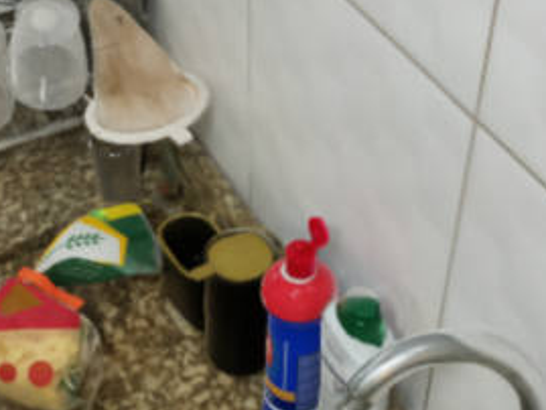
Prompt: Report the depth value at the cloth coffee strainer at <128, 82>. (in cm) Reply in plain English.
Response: The estimated depth of the cloth coffee strainer at <128, 82> from the camera is 115.0 centimeters.

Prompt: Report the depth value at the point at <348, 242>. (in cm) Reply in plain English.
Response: The estimated depth of the point at <348, 242> from the camera is 104.7 centimeters.

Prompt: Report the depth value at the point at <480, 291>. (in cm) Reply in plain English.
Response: The estimated depth of the point at <480, 291> from the camera is 85.8 centimeters.

